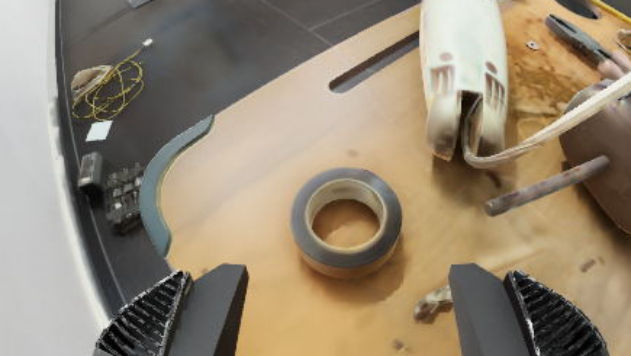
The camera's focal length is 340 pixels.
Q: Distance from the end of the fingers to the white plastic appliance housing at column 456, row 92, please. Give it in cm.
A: 10.4 cm
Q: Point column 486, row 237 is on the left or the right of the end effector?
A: right
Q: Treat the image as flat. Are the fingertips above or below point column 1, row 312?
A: above
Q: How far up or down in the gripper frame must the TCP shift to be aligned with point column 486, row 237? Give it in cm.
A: down by 3.2 cm
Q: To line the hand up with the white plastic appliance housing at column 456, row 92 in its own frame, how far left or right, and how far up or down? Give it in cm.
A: right by 6.0 cm, up by 3.4 cm
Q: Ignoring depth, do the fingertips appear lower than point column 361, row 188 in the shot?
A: yes
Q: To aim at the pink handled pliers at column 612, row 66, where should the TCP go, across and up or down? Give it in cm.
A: right by 24.6 cm, up by 4.0 cm
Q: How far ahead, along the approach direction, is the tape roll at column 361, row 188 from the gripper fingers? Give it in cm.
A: 4.8 cm
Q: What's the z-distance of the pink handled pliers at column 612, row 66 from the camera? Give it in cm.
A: 24.9 cm
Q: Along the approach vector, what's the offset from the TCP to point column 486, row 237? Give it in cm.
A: 3.1 cm
